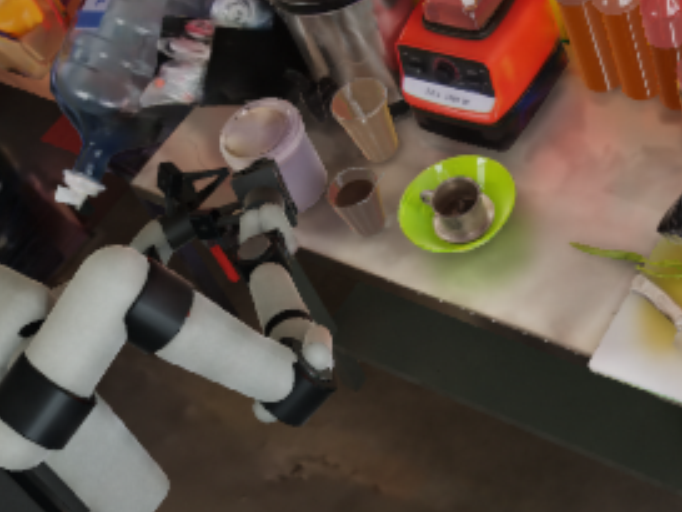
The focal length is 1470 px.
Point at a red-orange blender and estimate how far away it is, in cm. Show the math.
Pixel: (468, 101)
Edges: (402, 84), (566, 55)
Span in pixels = sqrt((566 - 402)^2 + (84 - 55)^2) = 167 px
Physical span: about 26.7 cm
Depth = focal length * physical span / span in pixels = 1470 * 26.7 / 167 = 235.0 cm
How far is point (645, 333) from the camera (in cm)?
194.9
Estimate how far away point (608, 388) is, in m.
2.637
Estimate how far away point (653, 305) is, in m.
1.973
